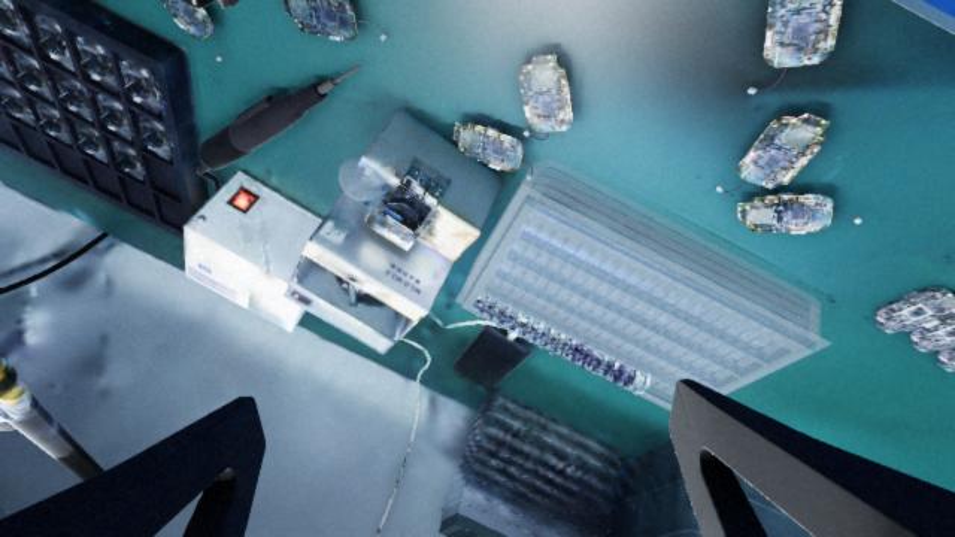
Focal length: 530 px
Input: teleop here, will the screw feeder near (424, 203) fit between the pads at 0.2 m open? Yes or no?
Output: Yes
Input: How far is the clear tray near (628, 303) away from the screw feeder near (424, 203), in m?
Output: ~0.231 m
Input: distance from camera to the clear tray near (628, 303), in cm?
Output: ~53.3 cm
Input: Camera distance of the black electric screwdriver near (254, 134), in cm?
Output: ~55.0 cm
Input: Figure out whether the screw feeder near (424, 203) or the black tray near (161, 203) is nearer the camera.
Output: The screw feeder
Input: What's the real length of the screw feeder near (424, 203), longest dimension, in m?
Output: ~0.227 m
